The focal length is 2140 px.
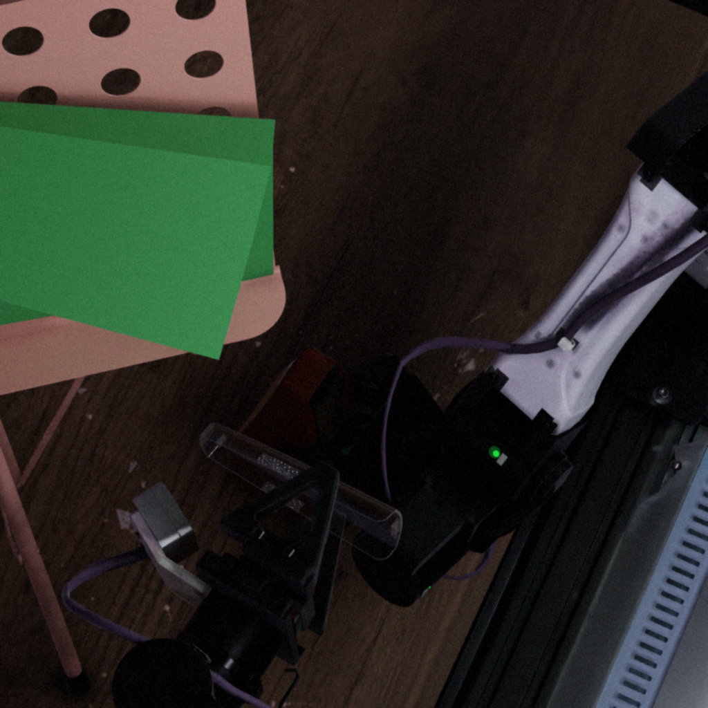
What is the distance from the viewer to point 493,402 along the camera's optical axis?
1368 mm

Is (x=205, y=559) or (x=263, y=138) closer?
(x=263, y=138)

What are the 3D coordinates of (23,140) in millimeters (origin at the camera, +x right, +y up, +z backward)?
(-162, 105, -1045)

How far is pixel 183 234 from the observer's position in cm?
106.6

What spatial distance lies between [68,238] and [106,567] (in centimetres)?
34.9

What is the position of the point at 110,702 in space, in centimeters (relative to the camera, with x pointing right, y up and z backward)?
(-18.2, -26.1, -159.7)

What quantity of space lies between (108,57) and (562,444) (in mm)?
464

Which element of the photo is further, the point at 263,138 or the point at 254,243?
the point at 254,243

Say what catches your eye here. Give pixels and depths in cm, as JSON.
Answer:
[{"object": "clear metronome cover", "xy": [251, 460], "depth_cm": 138.1}]

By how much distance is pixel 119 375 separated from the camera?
168.8 cm

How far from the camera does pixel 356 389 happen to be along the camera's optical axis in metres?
1.585

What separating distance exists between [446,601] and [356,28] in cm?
49.9

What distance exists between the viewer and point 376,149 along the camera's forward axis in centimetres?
176.4

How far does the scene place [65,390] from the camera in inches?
66.24

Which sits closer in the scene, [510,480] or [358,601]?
[510,480]

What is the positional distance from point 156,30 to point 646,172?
362 mm

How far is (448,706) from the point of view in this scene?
1618 millimetres

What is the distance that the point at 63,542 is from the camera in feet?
5.378
